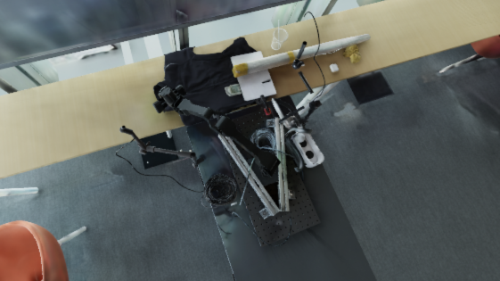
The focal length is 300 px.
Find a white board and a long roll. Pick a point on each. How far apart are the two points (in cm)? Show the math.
White board: pixel (253, 80), depth ~ 180.6 cm
Long roll: pixel (263, 64), depth ~ 178.6 cm
Difference in the image plane ~ 10.8 cm
Depth difference = 180.6 - 178.6 = 2.0 cm
Distance = sqrt(difference in the image plane**2 + depth difference**2) = sqrt(10.8**2 + 2.0**2) = 11.0 cm
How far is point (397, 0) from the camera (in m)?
2.119
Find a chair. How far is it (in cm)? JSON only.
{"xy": [9, 276], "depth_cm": 181.4}
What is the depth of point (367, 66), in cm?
191.2
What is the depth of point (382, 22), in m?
2.042
